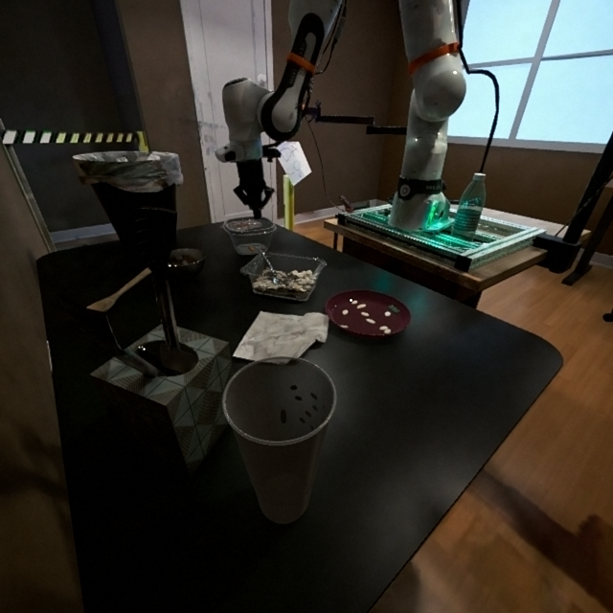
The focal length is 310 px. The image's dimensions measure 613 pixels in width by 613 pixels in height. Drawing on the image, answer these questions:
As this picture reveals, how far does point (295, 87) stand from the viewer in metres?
0.717

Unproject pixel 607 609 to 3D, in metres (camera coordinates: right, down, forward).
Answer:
(0.785, 0.790, 0.802)

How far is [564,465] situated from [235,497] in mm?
1347

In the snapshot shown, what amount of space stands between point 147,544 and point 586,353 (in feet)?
7.195

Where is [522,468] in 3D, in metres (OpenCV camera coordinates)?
(0.789, 0.593, 1.125)

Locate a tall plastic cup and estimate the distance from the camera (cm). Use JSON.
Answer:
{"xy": [270, 442], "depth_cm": 22.8}

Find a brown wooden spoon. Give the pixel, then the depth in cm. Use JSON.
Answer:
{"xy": [109, 301], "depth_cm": 71.3}

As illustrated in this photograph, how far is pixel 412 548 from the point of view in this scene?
0.319 metres

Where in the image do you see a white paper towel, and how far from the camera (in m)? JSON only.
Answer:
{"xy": [275, 336], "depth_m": 0.611}

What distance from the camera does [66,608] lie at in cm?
24.4

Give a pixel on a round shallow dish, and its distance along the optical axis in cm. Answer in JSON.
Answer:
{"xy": [335, 308], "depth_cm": 71.7}

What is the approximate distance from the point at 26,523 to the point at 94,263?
0.848 metres

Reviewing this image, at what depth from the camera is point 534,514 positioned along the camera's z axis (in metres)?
0.994

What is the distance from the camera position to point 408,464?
39.8 cm

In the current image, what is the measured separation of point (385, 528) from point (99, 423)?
40.4 centimetres

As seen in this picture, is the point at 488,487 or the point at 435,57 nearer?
the point at 435,57

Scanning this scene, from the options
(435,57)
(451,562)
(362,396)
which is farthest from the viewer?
(451,562)

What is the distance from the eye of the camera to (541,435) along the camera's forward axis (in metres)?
1.248

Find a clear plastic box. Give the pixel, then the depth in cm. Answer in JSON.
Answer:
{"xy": [259, 262], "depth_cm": 79.9}

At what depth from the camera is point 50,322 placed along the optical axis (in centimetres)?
65.4

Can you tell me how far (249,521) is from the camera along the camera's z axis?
0.338 m

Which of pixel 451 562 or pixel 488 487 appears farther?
pixel 488 487

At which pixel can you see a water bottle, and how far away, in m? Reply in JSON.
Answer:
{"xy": [472, 216], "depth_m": 0.870}
